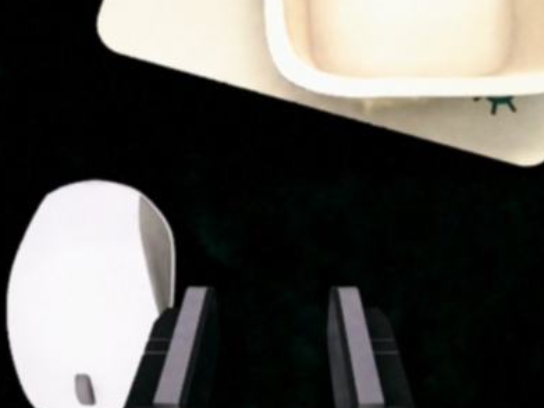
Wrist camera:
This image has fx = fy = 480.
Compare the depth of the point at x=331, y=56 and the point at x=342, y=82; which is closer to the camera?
the point at x=342, y=82
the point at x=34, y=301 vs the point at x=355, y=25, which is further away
the point at x=355, y=25
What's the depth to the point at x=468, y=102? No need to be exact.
8 in
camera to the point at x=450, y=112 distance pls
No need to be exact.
8 in
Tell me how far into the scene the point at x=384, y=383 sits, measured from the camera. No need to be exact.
4 in
